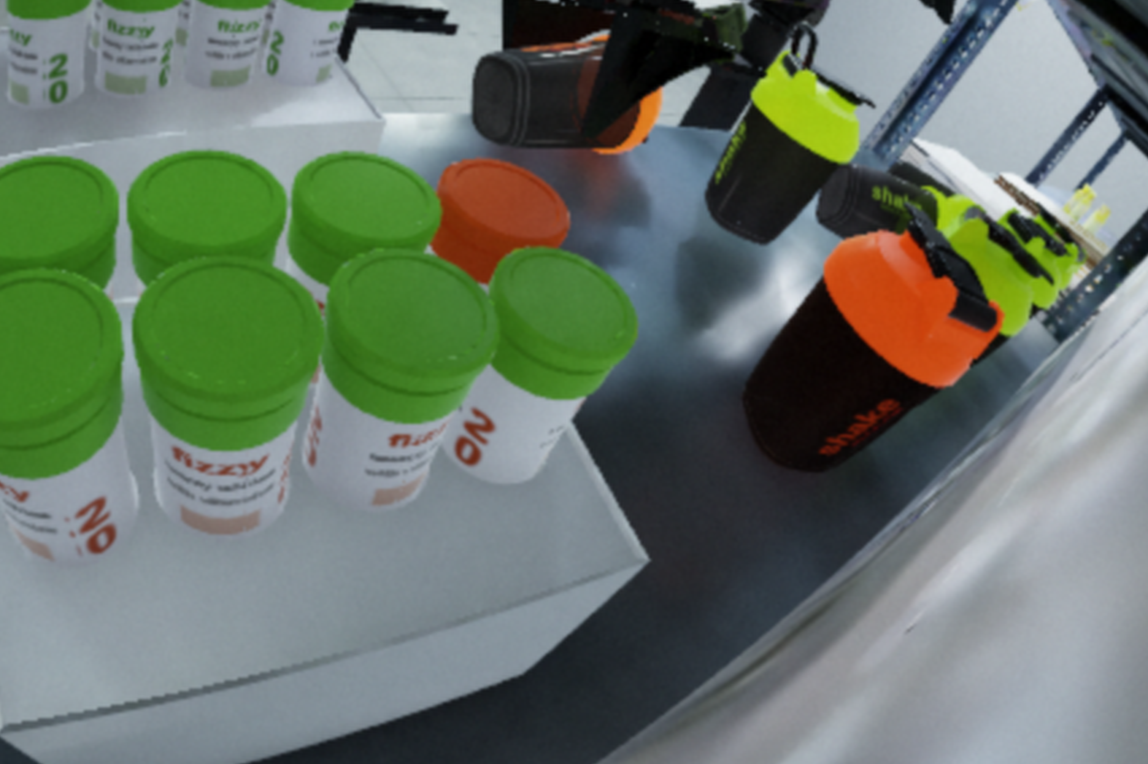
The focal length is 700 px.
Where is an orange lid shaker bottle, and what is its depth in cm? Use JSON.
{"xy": [809, 427], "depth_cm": 32.7}
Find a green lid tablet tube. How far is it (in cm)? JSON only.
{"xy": [374, 368], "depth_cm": 11.0}
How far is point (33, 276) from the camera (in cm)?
8.5
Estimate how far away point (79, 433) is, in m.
0.082
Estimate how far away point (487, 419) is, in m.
0.150
